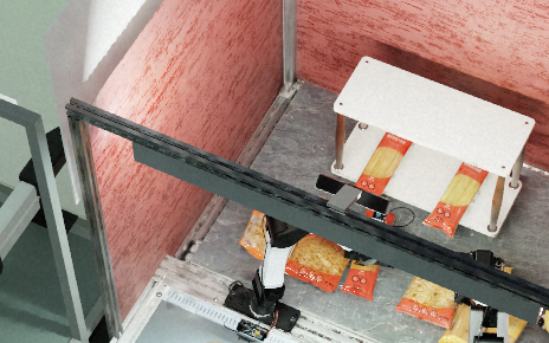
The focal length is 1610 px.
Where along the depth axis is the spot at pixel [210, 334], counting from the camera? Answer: ~4.24 m
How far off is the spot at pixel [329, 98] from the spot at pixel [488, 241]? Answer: ~0.66 m
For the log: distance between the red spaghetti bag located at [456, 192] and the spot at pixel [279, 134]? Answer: ~0.56 m
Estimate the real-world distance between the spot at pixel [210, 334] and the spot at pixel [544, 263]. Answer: ~0.93 m
